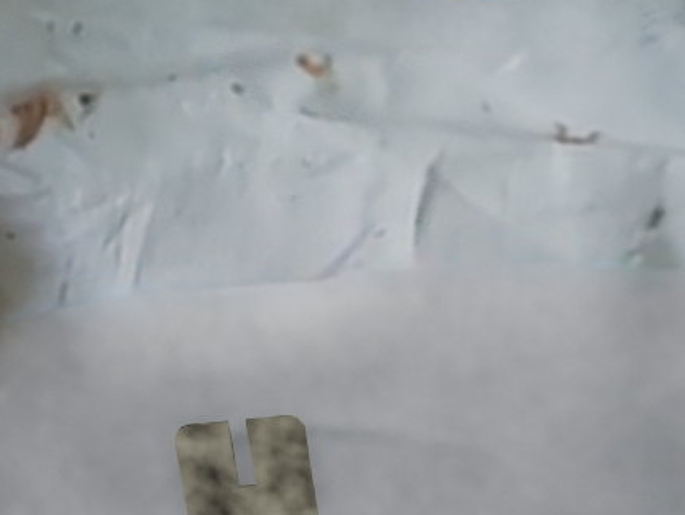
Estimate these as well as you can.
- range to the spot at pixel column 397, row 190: 0.248 m
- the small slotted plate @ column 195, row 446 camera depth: 0.271 m
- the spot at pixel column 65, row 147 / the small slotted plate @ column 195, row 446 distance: 0.106 m
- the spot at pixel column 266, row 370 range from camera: 0.266 m
